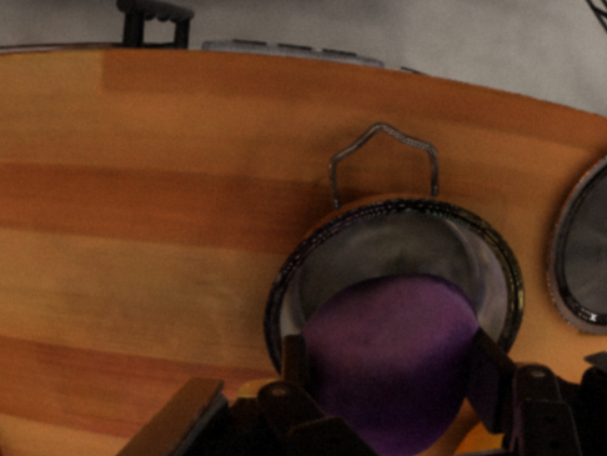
> Distance of pixel (x=561, y=49) relative to pixel (x=379, y=183) (centimetres)? Say it as you would aloud.
Seventy-one centimetres
> How far away from the viewer does pixel (x=471, y=130) sit (centimetres)? Say it as you would aloud.
Eighteen centimetres
> Using depth, how far is pixel (x=259, y=340) from pixel (x=395, y=229) (centimetres)? Say it as you would aloud.
Eight centimetres
